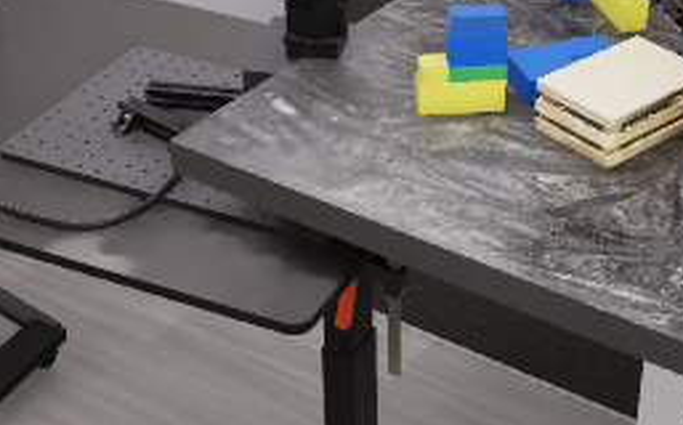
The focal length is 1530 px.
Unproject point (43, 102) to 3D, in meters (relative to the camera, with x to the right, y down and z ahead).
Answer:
(-0.384, -0.143, 2.055)

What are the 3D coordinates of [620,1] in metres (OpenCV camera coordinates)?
(0.336, -0.255, 1.833)

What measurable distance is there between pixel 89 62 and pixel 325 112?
565 mm

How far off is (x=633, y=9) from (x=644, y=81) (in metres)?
0.237

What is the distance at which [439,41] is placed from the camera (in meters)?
1.828

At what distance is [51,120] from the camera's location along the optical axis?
6.528 feet

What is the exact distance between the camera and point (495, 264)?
1447 millimetres

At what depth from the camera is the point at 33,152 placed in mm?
1926

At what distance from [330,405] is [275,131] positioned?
1.844ft

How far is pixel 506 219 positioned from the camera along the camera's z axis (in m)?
1.511

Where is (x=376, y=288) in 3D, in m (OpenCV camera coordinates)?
(0.069, 0.151, 3.062)

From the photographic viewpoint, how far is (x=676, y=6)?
1.495 meters

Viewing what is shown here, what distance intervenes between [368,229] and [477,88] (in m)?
0.242

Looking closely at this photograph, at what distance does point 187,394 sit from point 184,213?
103.4cm

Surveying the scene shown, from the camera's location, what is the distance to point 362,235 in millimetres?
1533

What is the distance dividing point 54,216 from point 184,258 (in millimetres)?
181

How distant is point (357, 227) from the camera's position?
5.027 ft

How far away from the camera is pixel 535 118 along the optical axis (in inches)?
64.94
